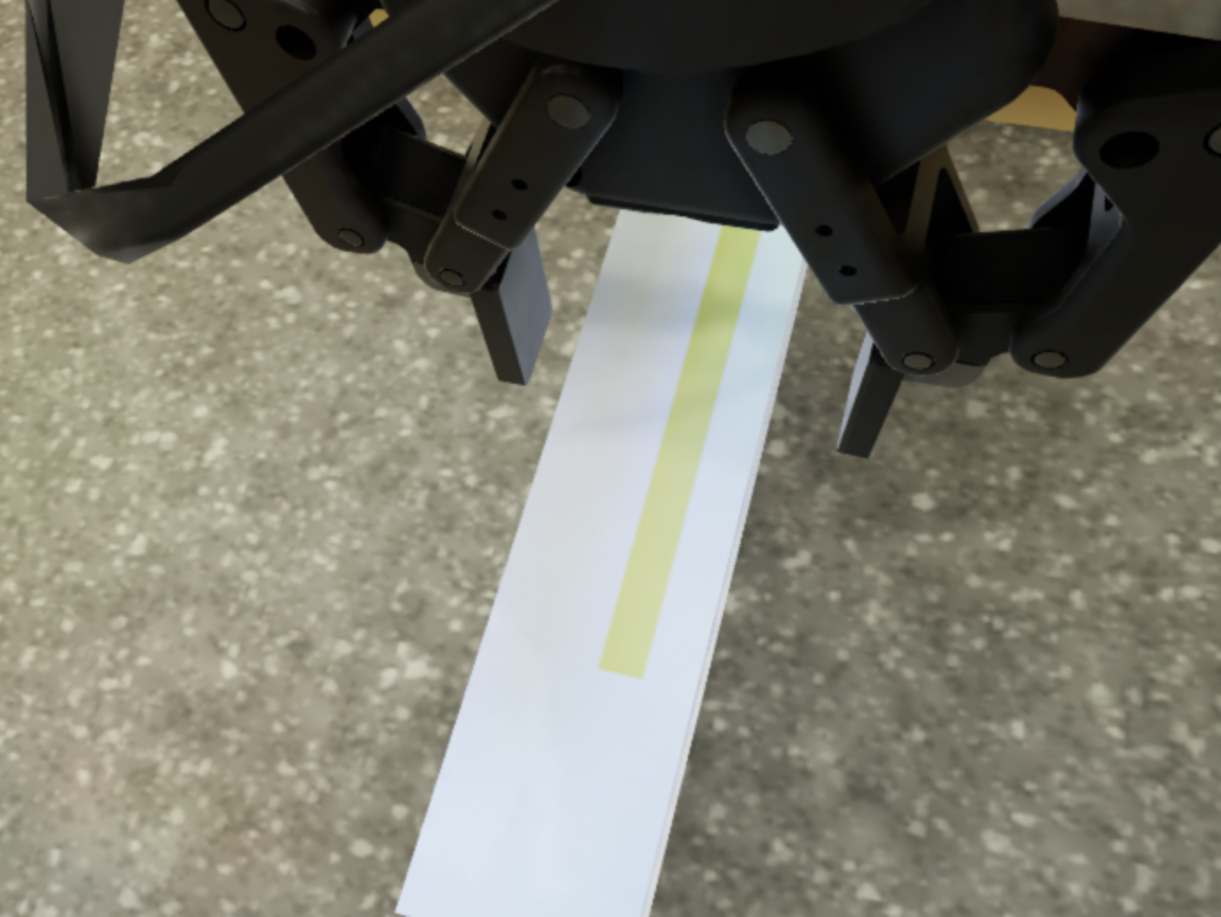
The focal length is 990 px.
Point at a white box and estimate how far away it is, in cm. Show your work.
Location: (620, 683)
Endpoints: (512, 544), (722, 611)
Size in pixels = √((722 − 512)² + (611 − 544)²) = 220 px
Physical size ≈ 4.2 cm
Distance = focal length × physical size ÷ size in pixels = 990 × 4.2 ÷ 220 = 18.9 cm
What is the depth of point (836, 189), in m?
0.13
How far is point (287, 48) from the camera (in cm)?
13.9
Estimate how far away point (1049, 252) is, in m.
0.15
